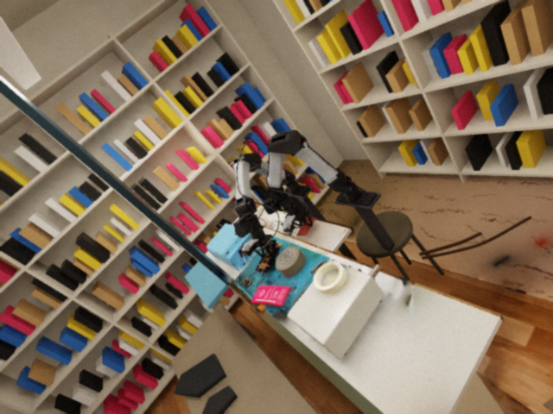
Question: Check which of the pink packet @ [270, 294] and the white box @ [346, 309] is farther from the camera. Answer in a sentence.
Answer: Of the two, the pink packet @ [270, 294] and the white box @ [346, 309], the farther is the pink packet.

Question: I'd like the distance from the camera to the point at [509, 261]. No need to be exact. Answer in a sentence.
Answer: The image puts the point at [509, 261] at a depth of 1.5 metres.

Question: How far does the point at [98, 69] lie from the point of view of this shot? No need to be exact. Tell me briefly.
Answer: The point at [98, 69] sits 2.1 metres from the camera.

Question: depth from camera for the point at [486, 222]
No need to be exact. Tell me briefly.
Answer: The point at [486, 222] is at a depth of 1.8 metres.

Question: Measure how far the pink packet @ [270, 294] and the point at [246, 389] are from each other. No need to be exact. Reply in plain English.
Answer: Straight-line distance, the pink packet @ [270, 294] to the point at [246, 389]: 0.6 metres.

